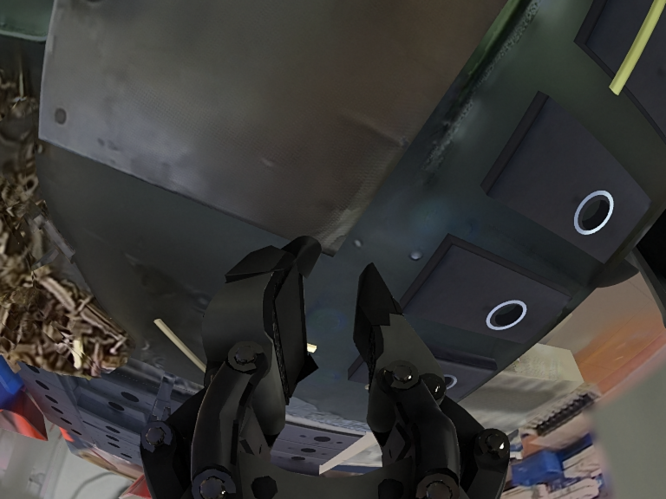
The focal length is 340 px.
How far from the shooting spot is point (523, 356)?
53.5 cm

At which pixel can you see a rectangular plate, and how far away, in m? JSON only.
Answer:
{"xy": [469, 282], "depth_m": 0.166}

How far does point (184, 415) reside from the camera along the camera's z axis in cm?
7.9

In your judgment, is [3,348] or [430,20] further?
[3,348]

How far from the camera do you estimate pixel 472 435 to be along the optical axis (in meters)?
0.077

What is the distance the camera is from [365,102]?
102 millimetres

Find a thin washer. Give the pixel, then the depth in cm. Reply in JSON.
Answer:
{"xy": [605, 194], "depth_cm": 12.7}

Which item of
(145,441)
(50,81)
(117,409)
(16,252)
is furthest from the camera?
(117,409)

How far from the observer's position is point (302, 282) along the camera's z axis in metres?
0.105

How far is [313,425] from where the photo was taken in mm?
306

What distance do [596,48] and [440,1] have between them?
72 millimetres

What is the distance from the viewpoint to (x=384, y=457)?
0.282 ft

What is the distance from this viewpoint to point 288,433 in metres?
0.323

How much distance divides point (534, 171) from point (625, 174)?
0.059m

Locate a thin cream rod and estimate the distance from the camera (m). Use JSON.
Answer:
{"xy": [197, 361], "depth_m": 0.232}

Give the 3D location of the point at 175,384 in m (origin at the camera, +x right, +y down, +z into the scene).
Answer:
(-0.144, 0.123, 0.271)

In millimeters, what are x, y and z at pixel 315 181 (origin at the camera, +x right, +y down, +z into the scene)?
(-6, -24, 120)

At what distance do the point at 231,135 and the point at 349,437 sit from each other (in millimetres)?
328

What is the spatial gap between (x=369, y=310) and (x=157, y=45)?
113mm

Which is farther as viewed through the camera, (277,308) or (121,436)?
(121,436)
